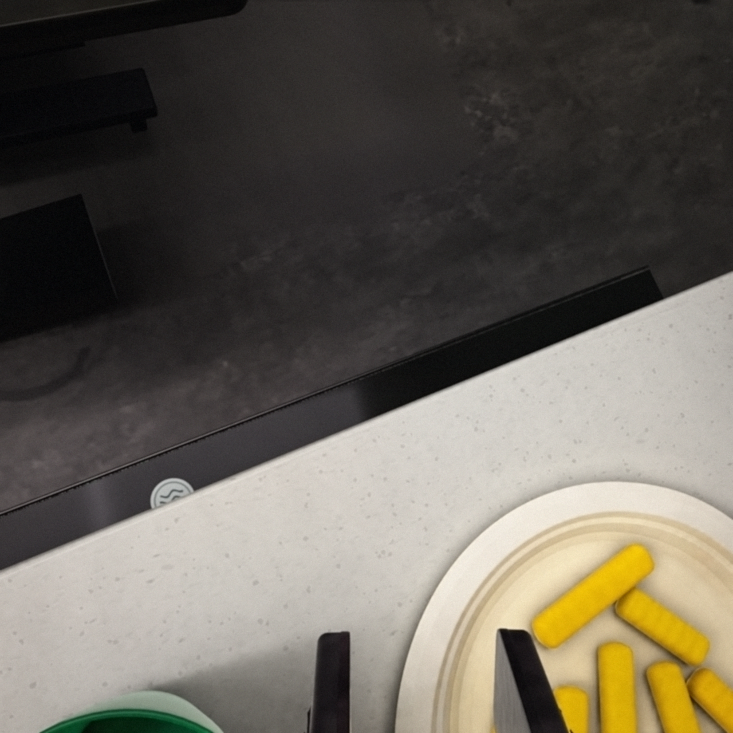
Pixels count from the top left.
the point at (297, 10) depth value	51.3 in.
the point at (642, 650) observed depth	11.1 in.
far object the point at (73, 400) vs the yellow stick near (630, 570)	The point at (73, 400).
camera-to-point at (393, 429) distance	11.1 in.
